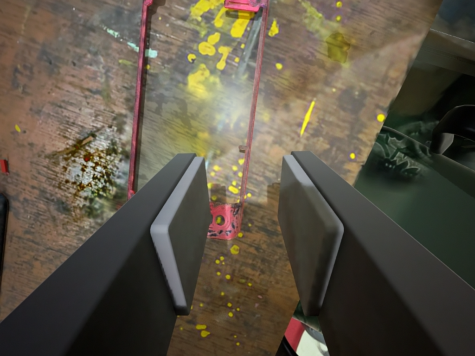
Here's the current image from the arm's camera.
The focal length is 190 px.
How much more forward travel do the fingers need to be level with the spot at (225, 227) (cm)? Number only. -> 3.2
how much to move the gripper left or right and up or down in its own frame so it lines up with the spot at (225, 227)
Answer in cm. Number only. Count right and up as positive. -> -1.1, -4.7
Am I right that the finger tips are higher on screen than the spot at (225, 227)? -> yes
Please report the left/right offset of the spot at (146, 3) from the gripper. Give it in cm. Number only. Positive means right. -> -5.8
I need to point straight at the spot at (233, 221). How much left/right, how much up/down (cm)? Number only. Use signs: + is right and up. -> -0.5, -4.3
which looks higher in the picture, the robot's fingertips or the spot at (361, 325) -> the robot's fingertips
